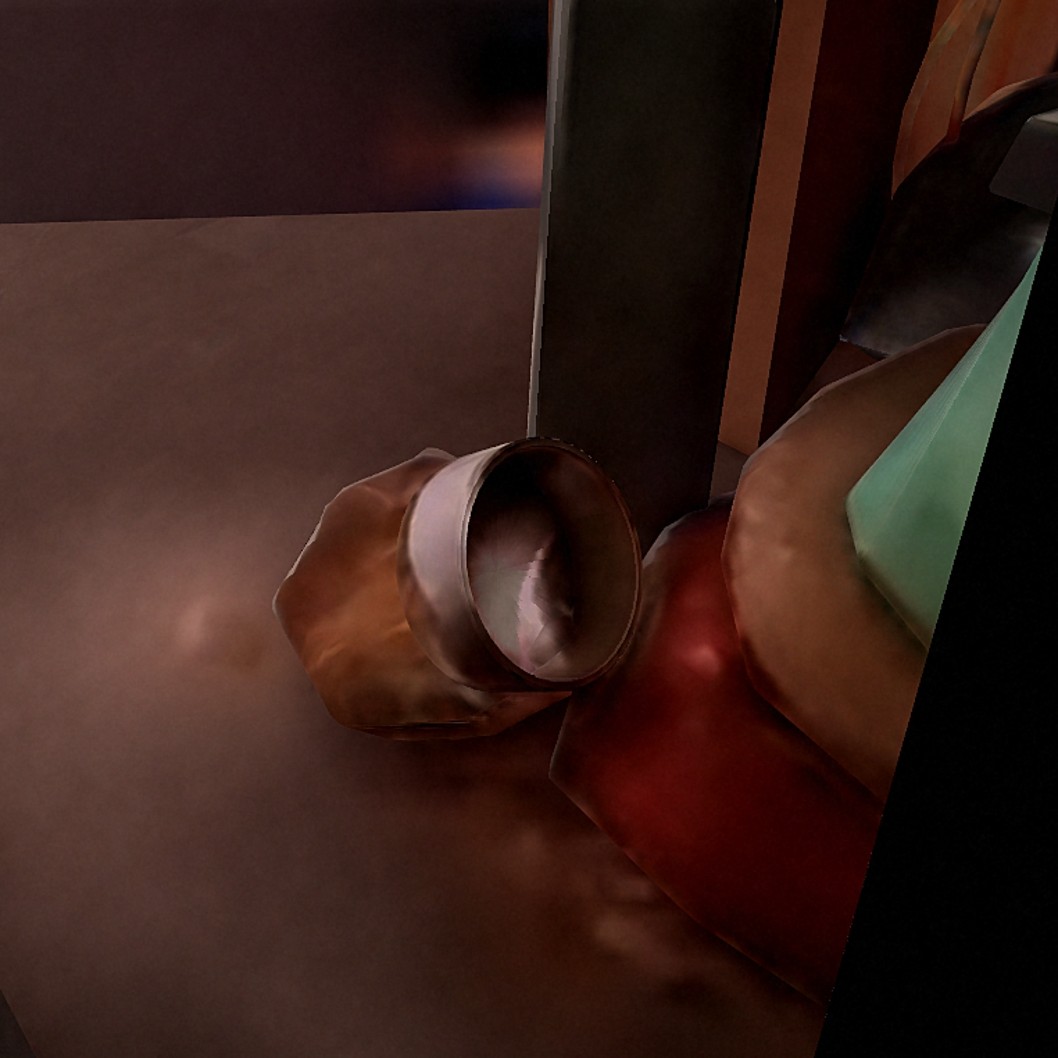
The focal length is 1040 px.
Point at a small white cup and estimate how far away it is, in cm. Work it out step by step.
Location: (468, 589)
Edge pixels: (515, 440), (522, 692)
Size in the image = √((522 - 515)² + (692 - 440)²) = 252 px
True size ≈ 9.2 cm
Depth = focal length · true size / size in the image = 1040 · 9.2 / 252 = 38.0 cm
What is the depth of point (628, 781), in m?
0.39
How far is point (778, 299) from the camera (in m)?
0.60
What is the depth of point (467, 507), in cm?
36.8
